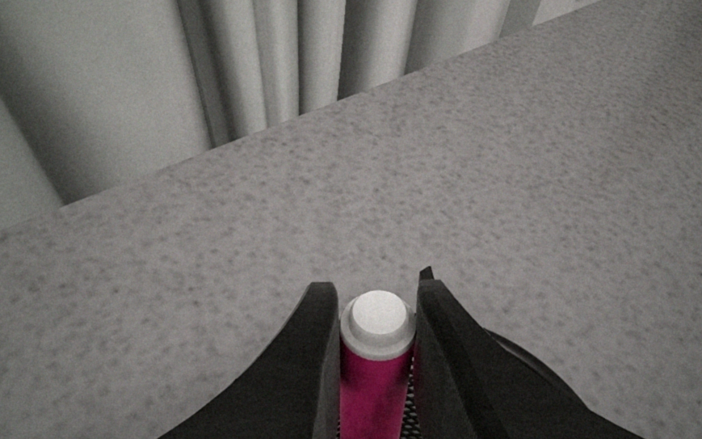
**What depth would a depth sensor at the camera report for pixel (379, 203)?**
Approx. 32.7 cm.

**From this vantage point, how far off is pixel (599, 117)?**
Approx. 41.5 cm.

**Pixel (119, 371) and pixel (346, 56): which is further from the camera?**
Pixel (346, 56).

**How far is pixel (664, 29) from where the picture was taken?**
Approx. 53.2 cm.

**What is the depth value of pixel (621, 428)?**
Approx. 6.4 cm.

